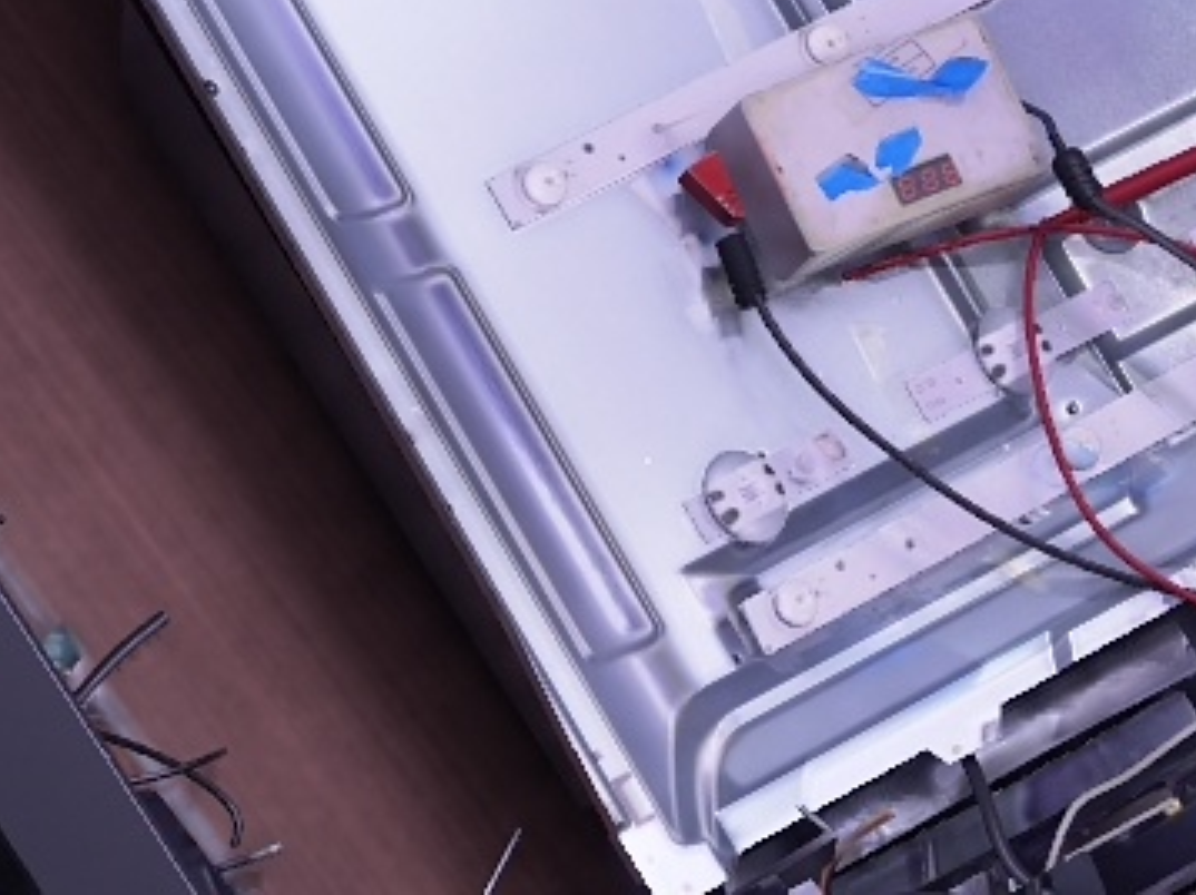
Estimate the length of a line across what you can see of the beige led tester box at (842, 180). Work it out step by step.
Real size ≈ 10.8 cm
Endpoints: (722, 226), (1038, 108)
Size in the image = √((1038 − 722)² + (226 − 108)²) = 337 px
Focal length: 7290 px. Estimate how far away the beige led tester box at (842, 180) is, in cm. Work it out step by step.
Depth = focal length × real size / size in the image = 7290 × 10.8 / 337 = 233.6 cm
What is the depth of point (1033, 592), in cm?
221.0
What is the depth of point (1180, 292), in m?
2.28
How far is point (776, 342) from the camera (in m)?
2.20
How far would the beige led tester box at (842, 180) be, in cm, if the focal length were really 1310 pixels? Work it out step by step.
Depth = focal length × real size / size in the image = 1310 × 10.8 / 337 = 42.0 cm
